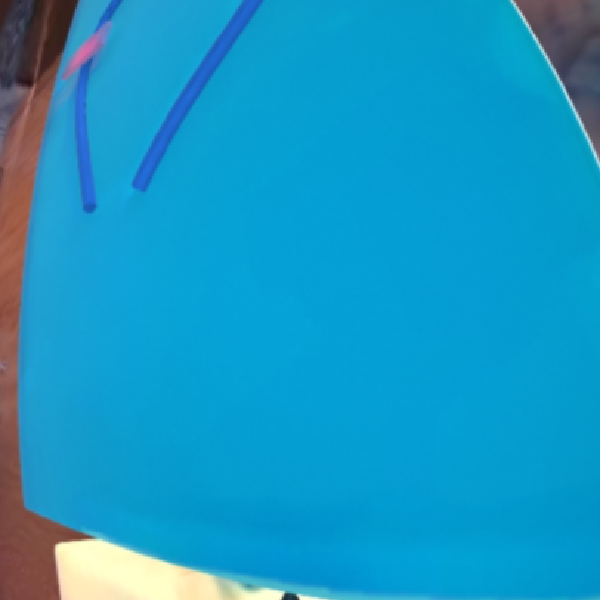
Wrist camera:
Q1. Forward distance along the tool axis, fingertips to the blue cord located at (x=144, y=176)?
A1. 1.7 centimeters.

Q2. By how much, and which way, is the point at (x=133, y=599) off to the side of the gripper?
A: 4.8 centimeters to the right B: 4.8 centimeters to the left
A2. B: 4.8 centimeters to the left

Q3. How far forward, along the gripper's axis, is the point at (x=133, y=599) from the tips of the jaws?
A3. 0.9 centimeters.

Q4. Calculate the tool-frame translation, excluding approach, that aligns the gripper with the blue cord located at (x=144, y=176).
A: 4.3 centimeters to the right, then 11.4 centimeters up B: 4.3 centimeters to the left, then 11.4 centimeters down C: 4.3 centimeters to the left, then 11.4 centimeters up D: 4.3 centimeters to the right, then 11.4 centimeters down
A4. C: 4.3 centimeters to the left, then 11.4 centimeters up

